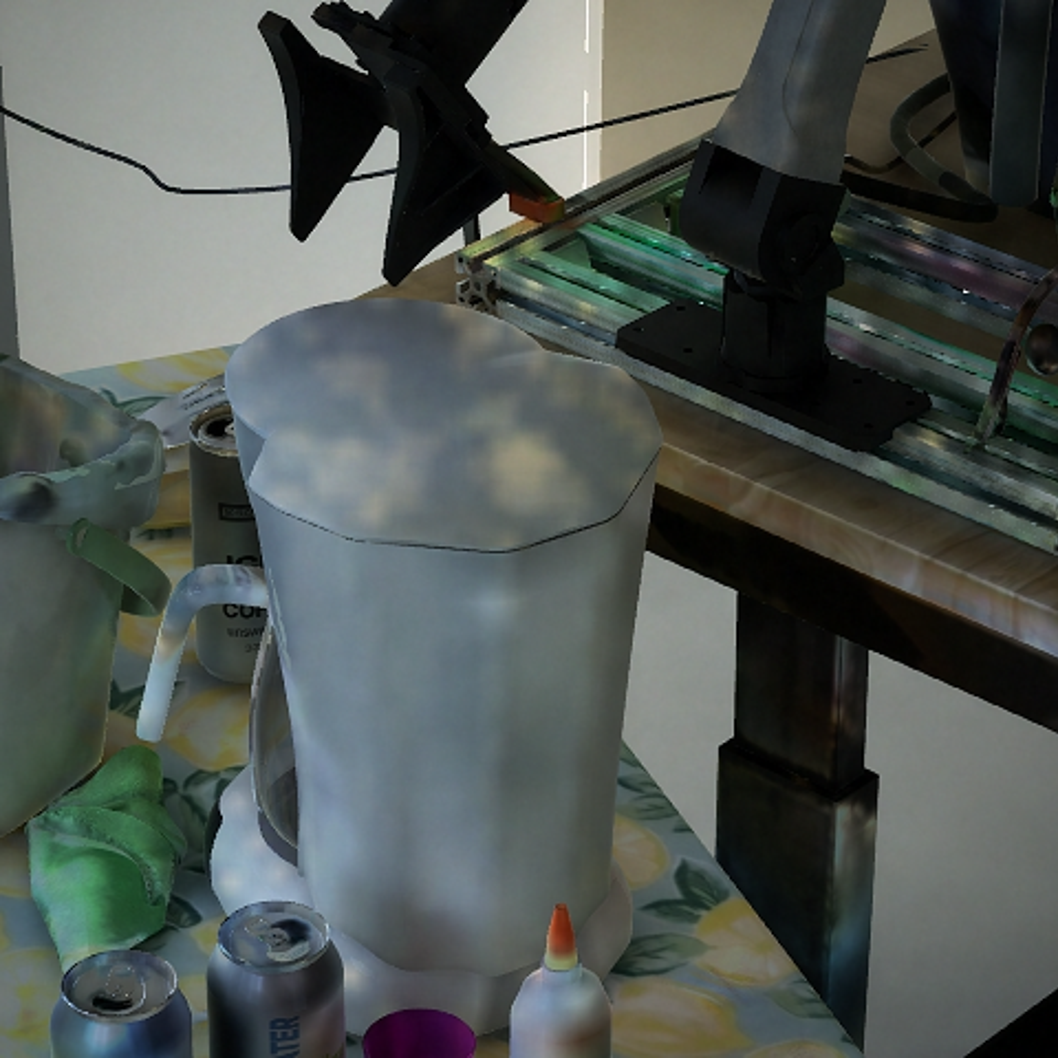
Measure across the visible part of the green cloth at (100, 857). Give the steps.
Physical span ≈ 8.9 cm
Edge pixels: (30, 884), (178, 828)
Apparent span = √((178 − 30)² + (884 − 828)²) = 158 px
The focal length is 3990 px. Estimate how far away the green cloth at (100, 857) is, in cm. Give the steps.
Depth = focal length × physical span / apparent span = 3990 × 8.9 / 158 = 224.8 cm
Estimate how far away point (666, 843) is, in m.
2.16
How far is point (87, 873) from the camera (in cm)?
207.7
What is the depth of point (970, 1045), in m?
3.25
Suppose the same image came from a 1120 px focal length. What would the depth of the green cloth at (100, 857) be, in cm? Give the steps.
Depth = focal length × physical span / apparent span = 1120 × 8.9 / 158 = 63.1 cm
